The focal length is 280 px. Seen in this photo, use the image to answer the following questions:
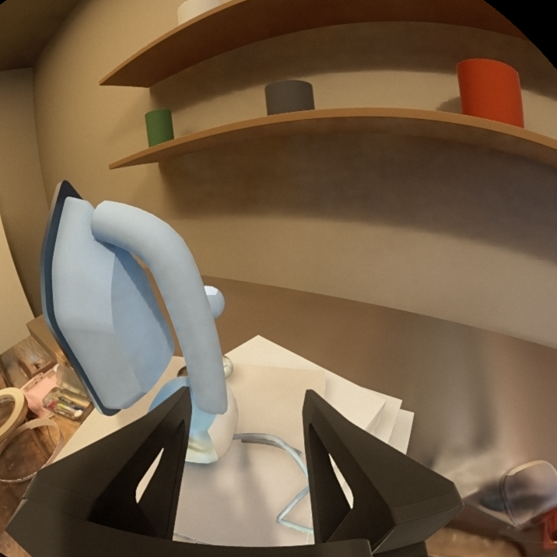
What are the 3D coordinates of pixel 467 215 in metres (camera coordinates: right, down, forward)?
(0.546, -0.200, 0.668)

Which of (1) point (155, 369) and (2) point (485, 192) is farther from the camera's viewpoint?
(2) point (485, 192)

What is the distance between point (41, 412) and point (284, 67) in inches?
49.19

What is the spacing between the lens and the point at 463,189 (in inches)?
25.55

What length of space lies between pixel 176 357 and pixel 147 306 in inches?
8.28

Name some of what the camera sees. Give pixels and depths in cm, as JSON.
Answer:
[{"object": "open metal pencil tin", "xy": [70, 381], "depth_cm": 54.8}, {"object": "electric iron", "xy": [76, 250], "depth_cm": 15.6}]

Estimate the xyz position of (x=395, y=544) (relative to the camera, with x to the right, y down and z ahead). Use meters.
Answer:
(0.030, 0.058, 0.038)

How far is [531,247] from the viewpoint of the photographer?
1.917 ft

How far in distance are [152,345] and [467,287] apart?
2.857ft

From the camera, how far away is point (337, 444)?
0.07 meters

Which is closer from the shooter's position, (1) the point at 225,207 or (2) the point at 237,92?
(2) the point at 237,92

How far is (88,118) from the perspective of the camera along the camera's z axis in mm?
1210

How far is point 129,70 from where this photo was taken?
72.6 centimetres

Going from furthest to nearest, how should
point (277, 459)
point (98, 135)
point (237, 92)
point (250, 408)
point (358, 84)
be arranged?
1. point (98, 135)
2. point (237, 92)
3. point (358, 84)
4. point (250, 408)
5. point (277, 459)

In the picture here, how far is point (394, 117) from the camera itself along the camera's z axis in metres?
0.47

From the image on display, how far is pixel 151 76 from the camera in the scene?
848 millimetres

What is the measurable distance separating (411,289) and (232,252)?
687 millimetres

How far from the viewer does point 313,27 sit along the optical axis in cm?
62.5
